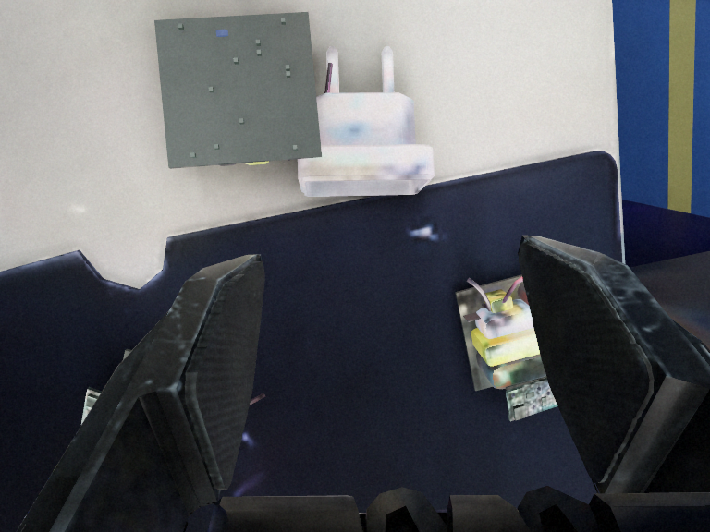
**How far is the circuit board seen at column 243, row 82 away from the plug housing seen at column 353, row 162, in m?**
0.04 m.

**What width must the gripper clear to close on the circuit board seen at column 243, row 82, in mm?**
45 mm.

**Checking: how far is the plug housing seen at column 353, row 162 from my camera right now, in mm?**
139 mm.

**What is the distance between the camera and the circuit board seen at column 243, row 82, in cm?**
14 cm.

